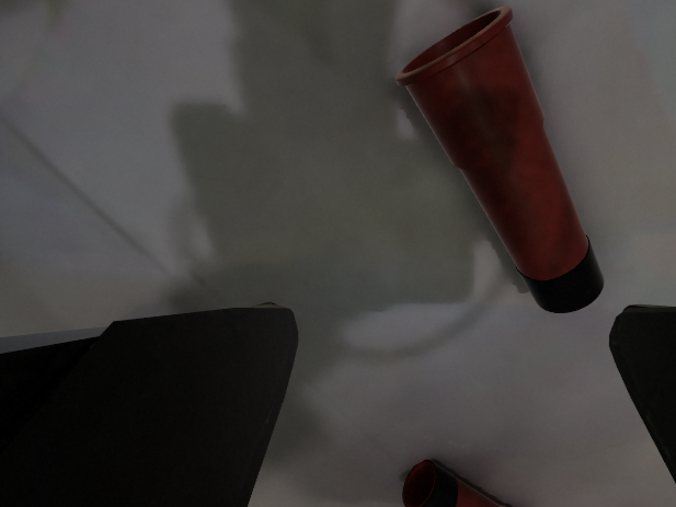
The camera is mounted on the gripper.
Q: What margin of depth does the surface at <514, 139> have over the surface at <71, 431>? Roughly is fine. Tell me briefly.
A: About 4 inches further away.
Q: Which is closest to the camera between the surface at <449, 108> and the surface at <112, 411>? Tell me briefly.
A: It looks like the surface at <112, 411> is nearer.
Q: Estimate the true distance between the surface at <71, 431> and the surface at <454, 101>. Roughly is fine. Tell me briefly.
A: Somewhere around 5 inches.
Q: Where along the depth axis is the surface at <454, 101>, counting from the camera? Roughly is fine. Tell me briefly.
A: Close to 5 inches.
